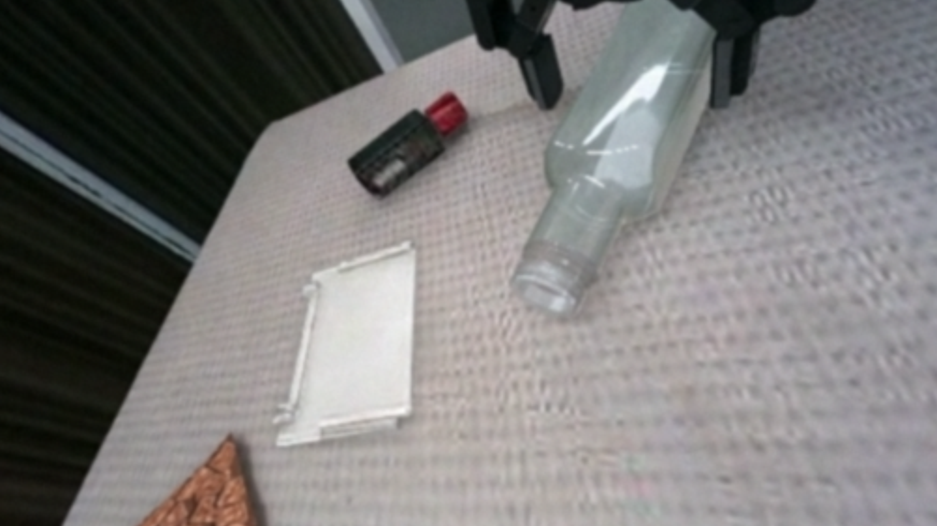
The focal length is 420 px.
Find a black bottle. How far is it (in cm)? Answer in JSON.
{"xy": [421, 141], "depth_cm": 34.3}
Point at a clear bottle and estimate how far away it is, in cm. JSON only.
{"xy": [655, 43], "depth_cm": 22.3}
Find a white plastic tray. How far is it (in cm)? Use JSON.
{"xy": [374, 294], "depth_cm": 30.3}
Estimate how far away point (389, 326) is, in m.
0.281
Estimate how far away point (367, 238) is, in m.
0.346
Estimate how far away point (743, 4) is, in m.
0.160
